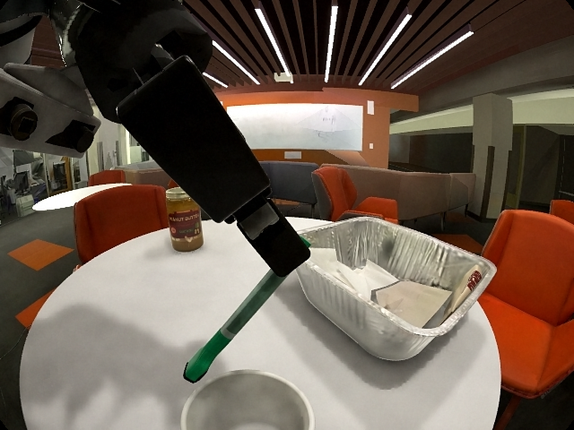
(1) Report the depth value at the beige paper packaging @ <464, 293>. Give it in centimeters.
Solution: around 23.0 cm
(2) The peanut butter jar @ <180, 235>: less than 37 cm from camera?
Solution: no
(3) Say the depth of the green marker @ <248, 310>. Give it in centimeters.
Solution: around 12.8 cm
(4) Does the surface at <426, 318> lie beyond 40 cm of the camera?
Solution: no
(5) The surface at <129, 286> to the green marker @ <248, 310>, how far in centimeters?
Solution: around 42.2 cm
